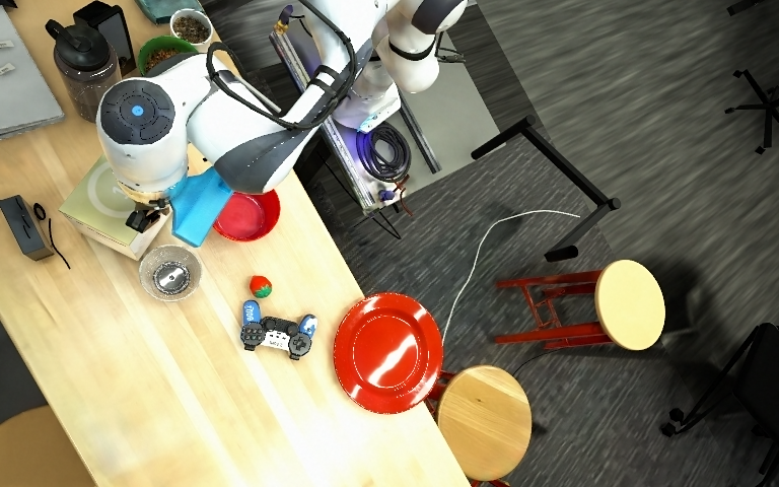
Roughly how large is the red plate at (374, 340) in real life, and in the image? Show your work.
Real size ~ 25.9 cm
Opposite edges: (388, 292), (388, 414)
Size in pixels = 414 - 292 = 122 px
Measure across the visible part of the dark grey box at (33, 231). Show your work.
Real size ~ 11.4 cm
Opposite edges: (16, 195), (45, 257)
Size in pixels = sqrt((45 - 16)**2 + (257 - 195)**2) = 68 px
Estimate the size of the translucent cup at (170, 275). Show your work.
Real size ~ 9.4 cm
Opposite edges: (170, 245), (170, 300)
Size in pixels = 300 - 245 = 55 px
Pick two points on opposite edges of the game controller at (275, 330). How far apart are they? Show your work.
Real size ~ 13.9 cm
Opposite edges: (242, 323), (312, 339)
Size in pixels = sqrt((312 - 242)**2 + (339 - 323)**2) = 72 px
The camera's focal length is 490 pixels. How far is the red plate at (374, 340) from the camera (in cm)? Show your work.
Distance from the camera = focal length * real size / size in pixels = 490 * 25.9 / 122 = 104.0 cm
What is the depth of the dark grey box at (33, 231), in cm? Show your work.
Distance from the camera = focal length * real size / size in pixels = 490 * 11.4 / 68 = 82.1 cm
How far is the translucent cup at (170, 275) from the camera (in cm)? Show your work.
Distance from the camera = focal length * real size / size in pixels = 490 * 9.4 / 55 = 83.7 cm
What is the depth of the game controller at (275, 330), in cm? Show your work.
Distance from the camera = focal length * real size / size in pixels = 490 * 13.9 / 72 = 94.6 cm
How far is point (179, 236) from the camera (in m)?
0.65
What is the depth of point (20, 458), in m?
1.05
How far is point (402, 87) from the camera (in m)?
1.07
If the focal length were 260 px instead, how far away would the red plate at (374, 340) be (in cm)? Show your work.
Distance from the camera = focal length * real size / size in pixels = 260 * 25.9 / 122 = 55.2 cm
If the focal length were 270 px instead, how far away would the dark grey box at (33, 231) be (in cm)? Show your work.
Distance from the camera = focal length * real size / size in pixels = 270 * 11.4 / 68 = 45.3 cm
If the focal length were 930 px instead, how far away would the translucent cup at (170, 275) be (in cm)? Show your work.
Distance from the camera = focal length * real size / size in pixels = 930 * 9.4 / 55 = 158.9 cm
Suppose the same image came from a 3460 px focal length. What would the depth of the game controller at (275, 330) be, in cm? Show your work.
Distance from the camera = focal length * real size / size in pixels = 3460 * 13.9 / 72 = 668.0 cm
